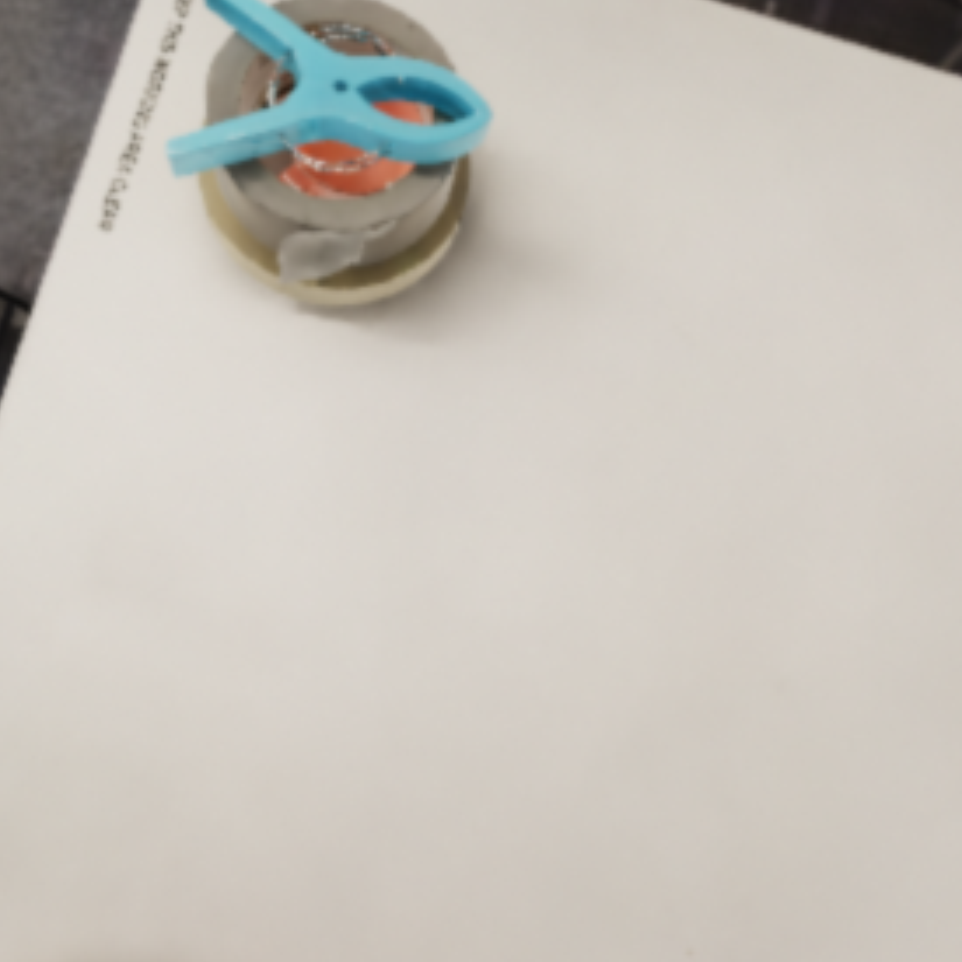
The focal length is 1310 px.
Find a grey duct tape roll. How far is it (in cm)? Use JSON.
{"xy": [327, 225], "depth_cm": 50.8}
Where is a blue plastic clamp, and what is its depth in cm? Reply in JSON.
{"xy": [341, 82], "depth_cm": 52.3}
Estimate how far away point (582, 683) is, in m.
0.563
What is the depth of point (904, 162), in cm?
65.6
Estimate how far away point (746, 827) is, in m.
0.564
